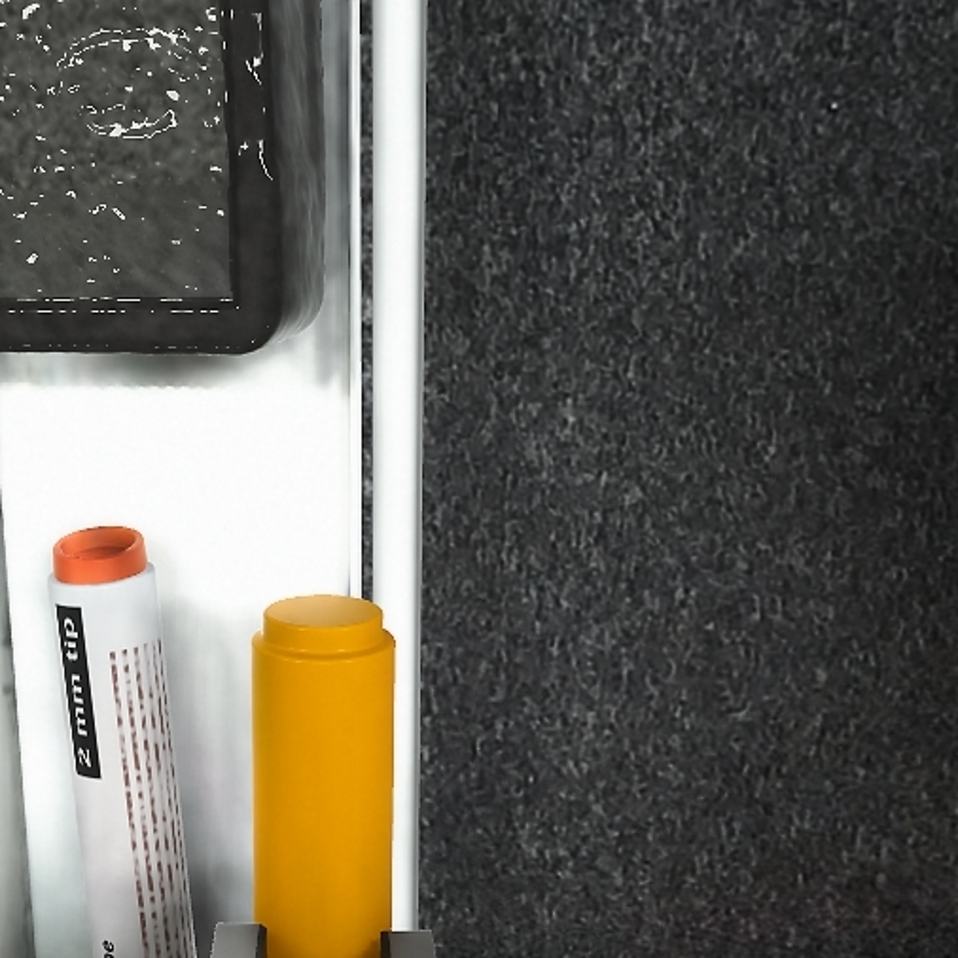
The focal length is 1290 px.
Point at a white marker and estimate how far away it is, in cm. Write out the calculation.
Location: (125, 618)
Opposite edges: (74, 799), (177, 786)
Size in pixels = √((177 - 74)² + (799 - 786)²) = 104 px
True size ≈ 1.8 cm
Distance from the camera = focal length × true size / size in pixels = 1290 × 1.8 / 104 = 22.3 cm
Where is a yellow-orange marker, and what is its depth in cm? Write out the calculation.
Location: (315, 690)
Opposite edges: (251, 842), (391, 842)
Size in pixels = 391 - 251 = 140 px
True size ≈ 1.9 cm
Distance from the camera = focal length × true size / size in pixels = 1290 × 1.9 / 140 = 17.5 cm
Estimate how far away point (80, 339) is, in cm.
18.1
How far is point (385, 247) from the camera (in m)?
0.794
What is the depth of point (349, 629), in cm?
16.7
